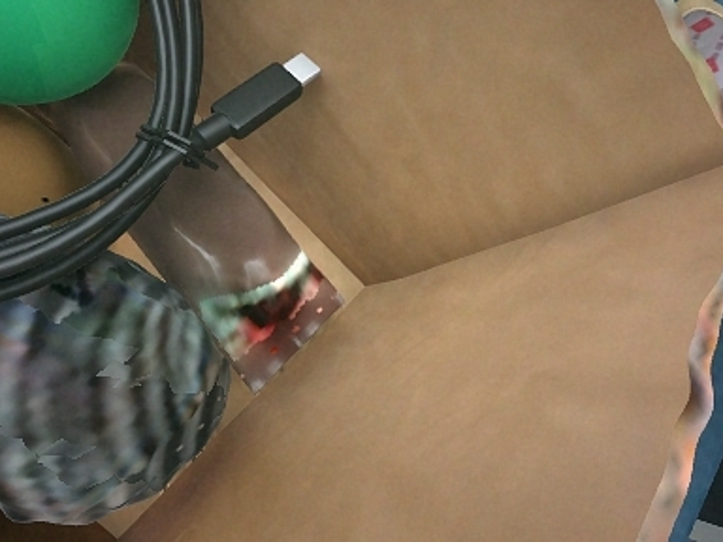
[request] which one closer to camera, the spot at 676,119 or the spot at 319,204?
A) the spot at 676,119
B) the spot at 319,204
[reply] A
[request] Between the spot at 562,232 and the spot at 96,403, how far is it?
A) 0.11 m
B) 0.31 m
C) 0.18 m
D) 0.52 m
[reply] A
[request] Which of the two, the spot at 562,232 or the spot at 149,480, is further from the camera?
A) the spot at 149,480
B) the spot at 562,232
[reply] A
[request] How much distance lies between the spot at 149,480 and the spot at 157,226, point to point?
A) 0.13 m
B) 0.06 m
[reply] B
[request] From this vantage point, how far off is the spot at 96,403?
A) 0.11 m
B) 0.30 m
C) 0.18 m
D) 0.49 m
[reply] A
